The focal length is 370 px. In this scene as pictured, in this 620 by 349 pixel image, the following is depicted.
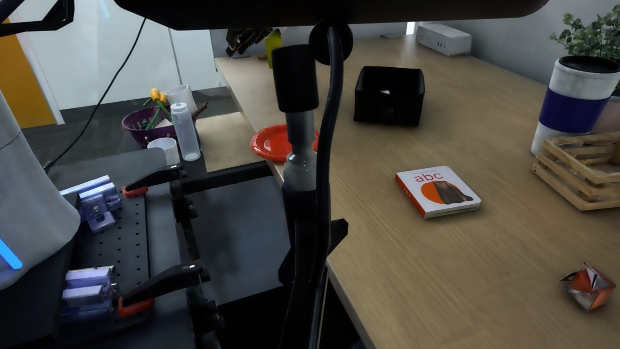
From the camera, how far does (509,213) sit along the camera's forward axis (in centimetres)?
52.4

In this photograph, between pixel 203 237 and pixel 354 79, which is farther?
pixel 203 237

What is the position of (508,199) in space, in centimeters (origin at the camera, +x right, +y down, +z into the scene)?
(29.7, 3.7, 55.1)

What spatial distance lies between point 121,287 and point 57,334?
10.4 centimetres

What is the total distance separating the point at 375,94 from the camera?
728 mm

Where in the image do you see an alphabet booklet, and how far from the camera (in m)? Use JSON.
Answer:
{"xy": [434, 187], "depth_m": 0.556}

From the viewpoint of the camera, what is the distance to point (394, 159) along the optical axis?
649 mm

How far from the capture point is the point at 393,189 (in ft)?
1.89

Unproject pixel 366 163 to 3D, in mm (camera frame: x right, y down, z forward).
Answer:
(97, -18, 638)

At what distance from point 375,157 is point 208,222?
61.7 centimetres

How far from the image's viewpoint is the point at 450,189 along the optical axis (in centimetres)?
55.1

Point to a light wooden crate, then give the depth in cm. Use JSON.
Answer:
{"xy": [606, 176], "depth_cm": 49.1}

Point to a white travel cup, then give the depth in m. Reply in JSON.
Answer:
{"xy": [566, 97], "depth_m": 0.564}

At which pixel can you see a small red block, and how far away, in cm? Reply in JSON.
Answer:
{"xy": [595, 291], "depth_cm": 37.9}

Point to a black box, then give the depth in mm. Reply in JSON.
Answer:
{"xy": [374, 110], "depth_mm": 745}

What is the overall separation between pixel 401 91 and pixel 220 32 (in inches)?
23.88

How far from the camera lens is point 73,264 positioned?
51.6cm

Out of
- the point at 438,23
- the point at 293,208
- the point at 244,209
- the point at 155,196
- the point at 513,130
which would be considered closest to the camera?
the point at 293,208

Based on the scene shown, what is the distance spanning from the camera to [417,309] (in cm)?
39.8

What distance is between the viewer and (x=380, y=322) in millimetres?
385

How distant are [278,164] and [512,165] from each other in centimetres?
39.8

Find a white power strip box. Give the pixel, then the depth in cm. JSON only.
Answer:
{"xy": [455, 39], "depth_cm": 110.5}
